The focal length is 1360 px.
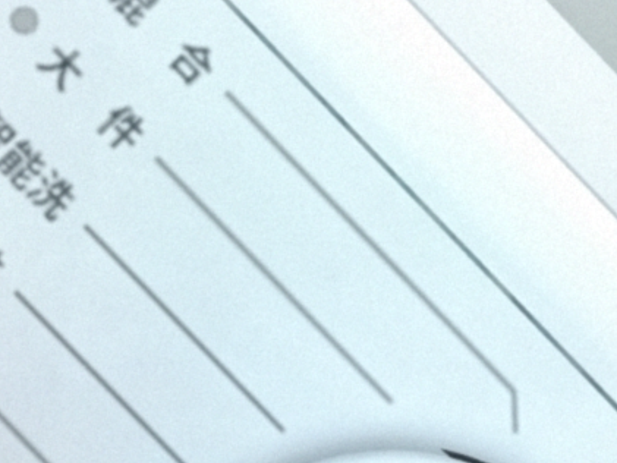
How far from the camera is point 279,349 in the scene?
5.94 inches

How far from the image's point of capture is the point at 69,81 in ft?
0.499

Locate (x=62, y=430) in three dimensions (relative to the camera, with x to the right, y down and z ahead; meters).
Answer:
(-0.027, 0.022, 0.152)

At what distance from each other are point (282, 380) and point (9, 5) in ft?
0.167

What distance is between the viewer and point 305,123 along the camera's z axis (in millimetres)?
152

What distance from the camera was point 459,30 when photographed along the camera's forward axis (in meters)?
0.198

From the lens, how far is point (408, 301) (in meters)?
0.151

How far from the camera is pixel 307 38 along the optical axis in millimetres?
153

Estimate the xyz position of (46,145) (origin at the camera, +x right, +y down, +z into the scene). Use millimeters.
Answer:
(-29, -9, 152)

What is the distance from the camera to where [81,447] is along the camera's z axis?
15.1 centimetres

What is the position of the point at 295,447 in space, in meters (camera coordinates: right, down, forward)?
(-0.001, 0.024, 0.151)

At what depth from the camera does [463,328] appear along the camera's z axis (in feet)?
0.495

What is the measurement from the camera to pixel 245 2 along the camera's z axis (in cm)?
15.3
